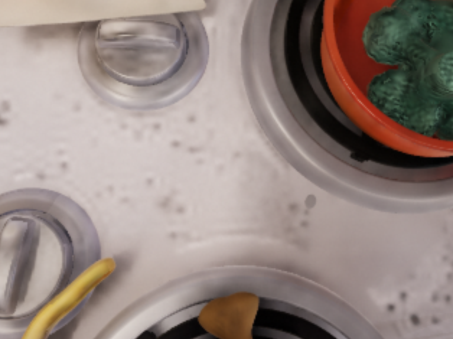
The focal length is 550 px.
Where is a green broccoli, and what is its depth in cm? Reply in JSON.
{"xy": [429, 31], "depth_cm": 20.6}
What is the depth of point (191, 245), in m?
0.212
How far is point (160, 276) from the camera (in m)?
0.208
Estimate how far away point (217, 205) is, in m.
0.218
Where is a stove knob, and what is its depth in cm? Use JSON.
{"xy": [153, 45], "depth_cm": 21.9}
